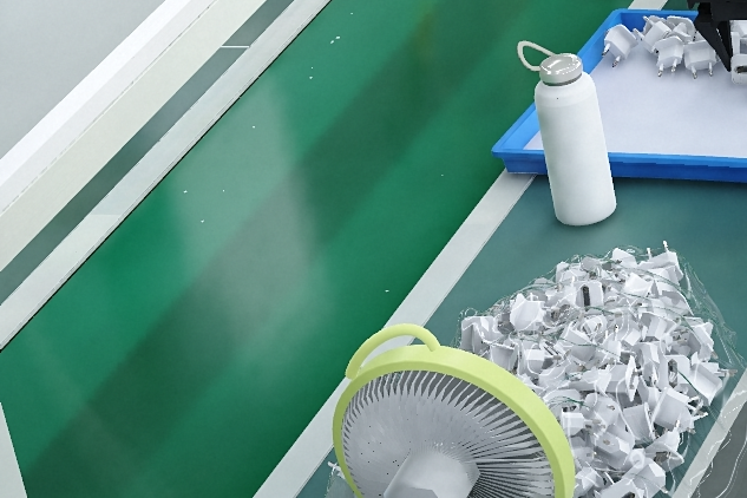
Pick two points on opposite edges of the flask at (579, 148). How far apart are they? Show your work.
Real size ≈ 6.2 cm
Endpoints: (545, 155), (605, 144)
Apparent size = √((605 - 545)² + (155 - 144)²) = 61 px
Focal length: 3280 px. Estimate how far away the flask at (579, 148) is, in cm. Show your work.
Distance from the camera = focal length · real size / apparent size = 3280 · 6.2 / 61 = 333.4 cm
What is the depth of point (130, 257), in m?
3.50
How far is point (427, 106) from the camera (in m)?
3.71
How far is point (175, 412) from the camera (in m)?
3.18
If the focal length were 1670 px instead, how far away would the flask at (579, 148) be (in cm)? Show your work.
Distance from the camera = focal length · real size / apparent size = 1670 · 6.2 / 61 = 169.7 cm
